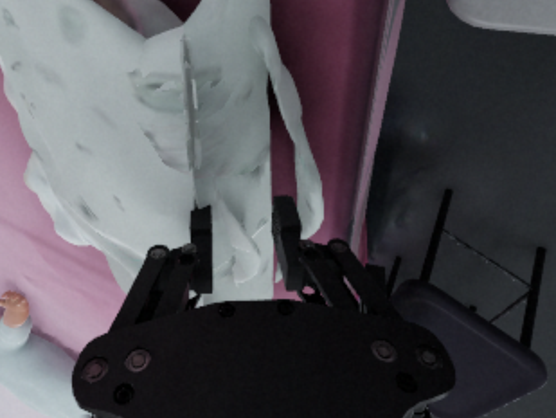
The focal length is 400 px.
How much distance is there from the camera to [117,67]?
0.109 meters

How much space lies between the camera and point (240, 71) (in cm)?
12.6

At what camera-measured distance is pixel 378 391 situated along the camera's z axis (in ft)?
0.338

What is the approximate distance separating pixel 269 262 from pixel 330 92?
0.112 metres

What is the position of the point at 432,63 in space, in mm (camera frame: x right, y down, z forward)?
(296, -307, 821)

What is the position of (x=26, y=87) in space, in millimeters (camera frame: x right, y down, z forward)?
(-113, -55, 156)

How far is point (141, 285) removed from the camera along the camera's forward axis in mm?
122

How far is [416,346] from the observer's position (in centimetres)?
11.3

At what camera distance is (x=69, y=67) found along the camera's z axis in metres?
0.120

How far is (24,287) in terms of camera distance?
568 mm

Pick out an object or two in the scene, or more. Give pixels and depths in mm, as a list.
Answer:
- stool (499, 379): 924 mm
- pale printed baby garment (159, 118): 116 mm
- baby doll (13, 363): 680 mm

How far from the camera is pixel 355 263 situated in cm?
13.7
